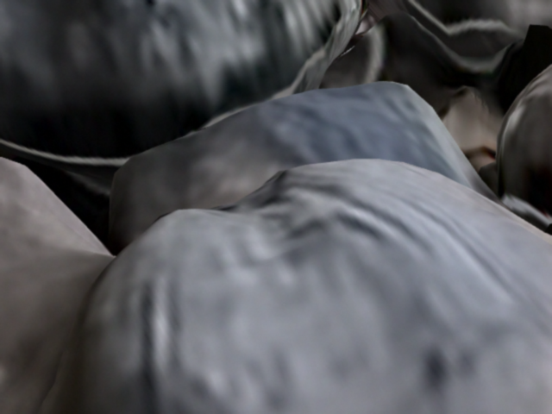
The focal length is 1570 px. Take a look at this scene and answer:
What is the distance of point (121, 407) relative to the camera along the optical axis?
307mm

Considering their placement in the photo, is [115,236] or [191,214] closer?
[191,214]

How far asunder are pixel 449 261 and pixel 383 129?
12.1 cm

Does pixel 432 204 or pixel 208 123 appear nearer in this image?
pixel 432 204

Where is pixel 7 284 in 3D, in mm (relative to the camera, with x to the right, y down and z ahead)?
(-62, 18, 366)

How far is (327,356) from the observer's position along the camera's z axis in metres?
0.308

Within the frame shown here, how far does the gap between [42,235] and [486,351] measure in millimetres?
123

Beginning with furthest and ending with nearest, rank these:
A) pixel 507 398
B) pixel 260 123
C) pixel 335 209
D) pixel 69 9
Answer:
pixel 69 9, pixel 260 123, pixel 335 209, pixel 507 398

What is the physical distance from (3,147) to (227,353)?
0.219m

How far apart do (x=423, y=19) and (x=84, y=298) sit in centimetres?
25.4

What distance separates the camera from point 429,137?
1.457 feet

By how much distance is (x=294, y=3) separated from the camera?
496 mm

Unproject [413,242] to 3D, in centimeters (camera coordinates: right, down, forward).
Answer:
(2.8, 0.7, 31.8)

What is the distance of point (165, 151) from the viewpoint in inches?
17.32

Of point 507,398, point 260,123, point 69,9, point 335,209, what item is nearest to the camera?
point 507,398

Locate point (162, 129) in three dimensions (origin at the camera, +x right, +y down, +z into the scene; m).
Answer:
(-0.035, -0.024, 0.483)

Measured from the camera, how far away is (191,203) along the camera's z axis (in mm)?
425

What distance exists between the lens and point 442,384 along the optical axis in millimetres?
303

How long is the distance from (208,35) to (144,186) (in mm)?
66

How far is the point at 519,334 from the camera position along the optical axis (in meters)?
0.309

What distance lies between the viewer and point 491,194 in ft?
1.507

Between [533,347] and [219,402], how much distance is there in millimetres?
62

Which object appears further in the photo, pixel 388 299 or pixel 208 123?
pixel 208 123
